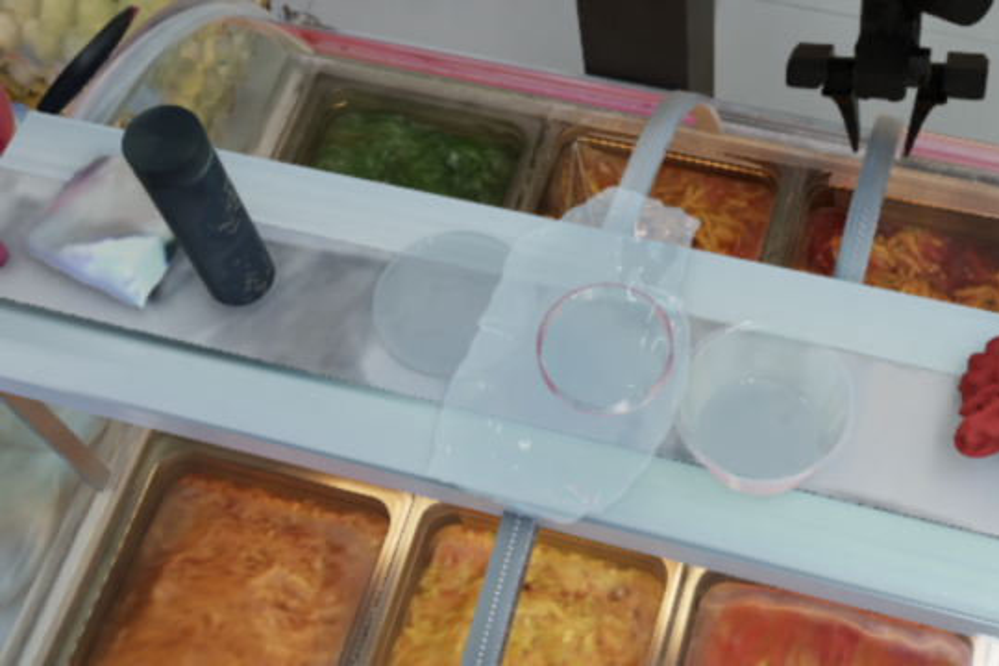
> Edge to edge, how wide is the clear plastic tub located at 779,391?
[A] 0.14 meters
[B] 0.09 meters
A
> Tell me the distance from the viewpoint to the small pouch located at 76,241.
[A] 2.68 meters
[B] 1.31 meters
[C] 5.47 meters
[D] 11.20 meters
B
> From where this photo was taken, how far away is the clear plastic tub located at 779,391?
[A] 0.26 meters
[B] 1.23 meters
[C] 0.57 meters
B
